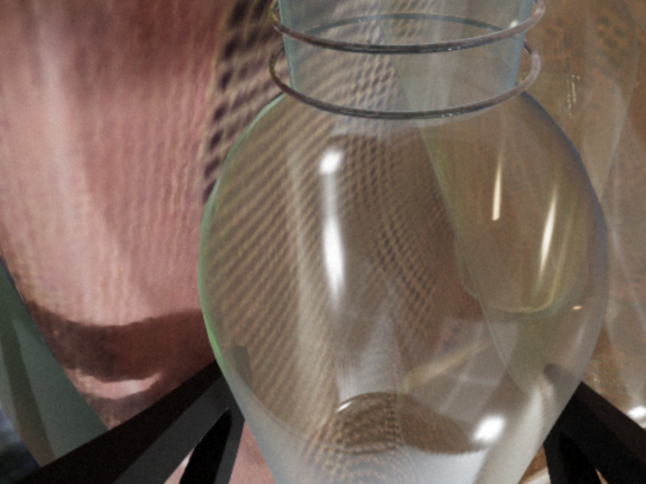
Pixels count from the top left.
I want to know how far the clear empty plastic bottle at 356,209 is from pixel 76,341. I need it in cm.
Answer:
~5.8 cm
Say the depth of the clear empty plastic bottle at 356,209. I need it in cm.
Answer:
~4.1 cm
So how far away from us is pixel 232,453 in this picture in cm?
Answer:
~10.3 cm
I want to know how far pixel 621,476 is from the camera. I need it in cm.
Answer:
~6.7 cm
